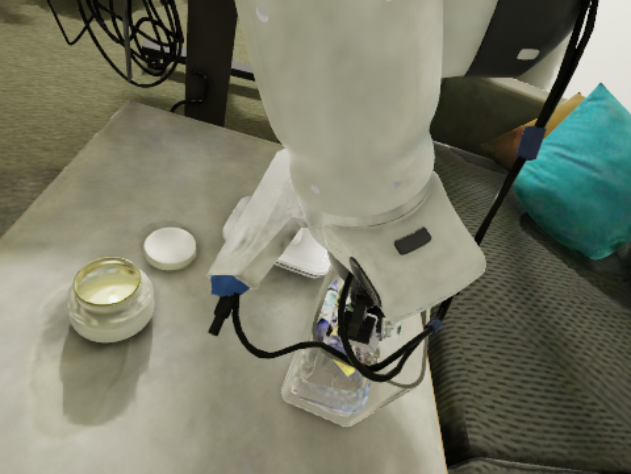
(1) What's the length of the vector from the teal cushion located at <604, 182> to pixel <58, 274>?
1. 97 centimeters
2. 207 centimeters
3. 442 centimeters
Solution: 1. 97 centimeters
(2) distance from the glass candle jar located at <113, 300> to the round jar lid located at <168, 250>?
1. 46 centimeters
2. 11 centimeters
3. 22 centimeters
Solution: 2. 11 centimeters
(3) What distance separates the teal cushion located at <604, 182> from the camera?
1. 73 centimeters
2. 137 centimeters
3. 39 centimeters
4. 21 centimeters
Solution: 1. 73 centimeters
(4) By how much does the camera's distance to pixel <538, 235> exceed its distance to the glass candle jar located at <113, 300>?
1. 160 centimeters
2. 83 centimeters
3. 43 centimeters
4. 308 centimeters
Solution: 3. 43 centimeters
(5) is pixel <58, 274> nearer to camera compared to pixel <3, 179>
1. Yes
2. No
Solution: 1. Yes
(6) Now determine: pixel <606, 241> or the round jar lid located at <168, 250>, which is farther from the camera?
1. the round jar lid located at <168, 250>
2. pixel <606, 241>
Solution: 2. pixel <606, 241>
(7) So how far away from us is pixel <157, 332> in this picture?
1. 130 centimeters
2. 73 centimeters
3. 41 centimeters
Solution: 3. 41 centimeters
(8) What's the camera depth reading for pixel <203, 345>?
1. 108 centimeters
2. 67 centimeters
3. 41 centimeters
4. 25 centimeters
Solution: 3. 41 centimeters
